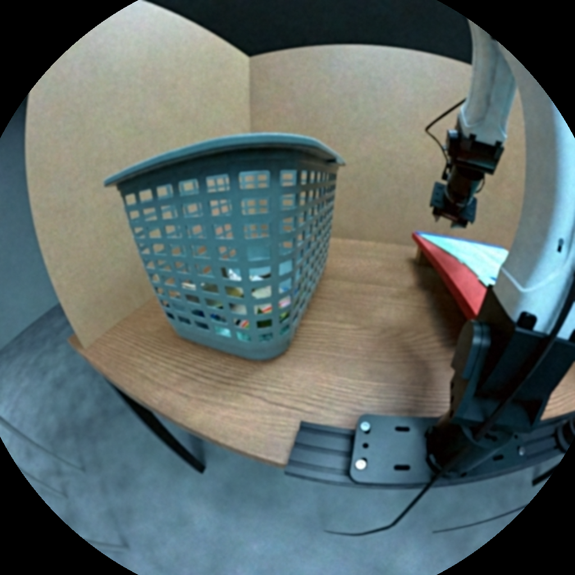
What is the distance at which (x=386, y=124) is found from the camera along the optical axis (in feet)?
1.900

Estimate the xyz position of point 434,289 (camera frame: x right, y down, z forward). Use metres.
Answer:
(0.365, 0.005, 0.470)

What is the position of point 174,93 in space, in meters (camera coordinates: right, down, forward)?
(-0.286, -0.494, 0.363)

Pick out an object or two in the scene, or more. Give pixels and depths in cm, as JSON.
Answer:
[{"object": "shirt", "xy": [487, 255], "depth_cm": 43.2}, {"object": "board", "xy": [428, 255], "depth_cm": 46.0}, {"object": "grey plastic basket", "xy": [156, 173], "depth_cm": 18.2}]

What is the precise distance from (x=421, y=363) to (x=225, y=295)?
292mm

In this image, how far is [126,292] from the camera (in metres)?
0.399

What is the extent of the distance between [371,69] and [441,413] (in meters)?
0.977

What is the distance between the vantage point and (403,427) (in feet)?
0.531

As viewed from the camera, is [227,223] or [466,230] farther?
[466,230]

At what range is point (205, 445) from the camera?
0.775 meters

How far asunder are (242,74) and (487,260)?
1.016 meters

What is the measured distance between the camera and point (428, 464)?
12.1 cm

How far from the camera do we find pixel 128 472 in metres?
0.567

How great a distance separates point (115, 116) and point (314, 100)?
65.6 centimetres

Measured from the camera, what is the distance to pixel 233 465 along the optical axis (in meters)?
0.702

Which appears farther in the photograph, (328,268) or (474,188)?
(328,268)

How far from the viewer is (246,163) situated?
0.526 ft

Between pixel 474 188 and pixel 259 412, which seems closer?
pixel 259 412
